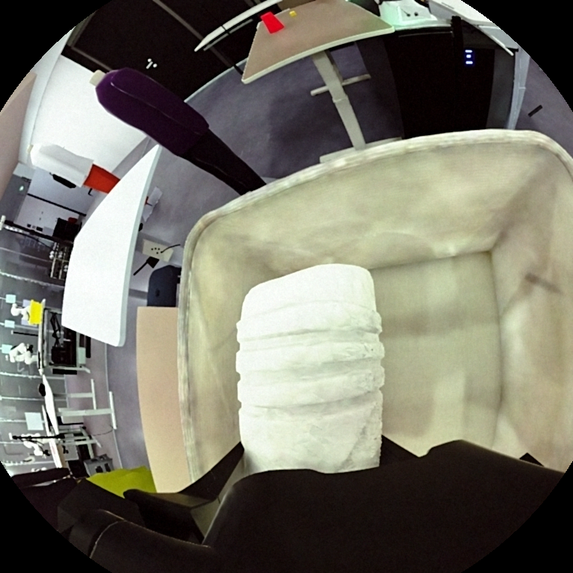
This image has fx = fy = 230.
Q1. Depth of the white rolled towel at column 315, row 340 from the viewer? A rough figure will do. Don't use digits.
A1. Ten centimetres

Q2. Estimate depth: the spot at column 355, row 464. A rough figure will do. Don't use digits.
A2. Eight centimetres

Q3. Roughly how far is the white rolled towel at column 315, row 340 from the spot at column 189, row 343 in the actual scene? A rough figure will do. Don't use digits.
A3. Eight centimetres

